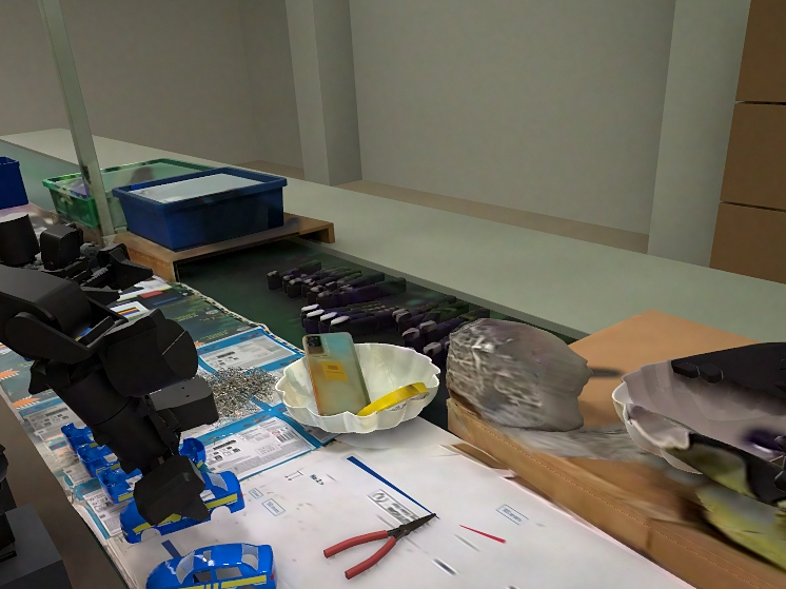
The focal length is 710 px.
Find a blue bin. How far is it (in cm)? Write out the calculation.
Location: (226, 215)
Endpoints: (126, 223), (282, 193)
Size in the image = √((282 - 126)² + (223 - 193)²) = 159 px
True size ≈ 41.7 cm
Depth = focal length × true size / size in the image = 710 × 41.7 / 159 = 186.2 cm
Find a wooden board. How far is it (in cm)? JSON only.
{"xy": [155, 260], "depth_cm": 164.0}
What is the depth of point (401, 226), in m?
1.925
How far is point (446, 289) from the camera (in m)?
1.472
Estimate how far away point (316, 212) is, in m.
2.141
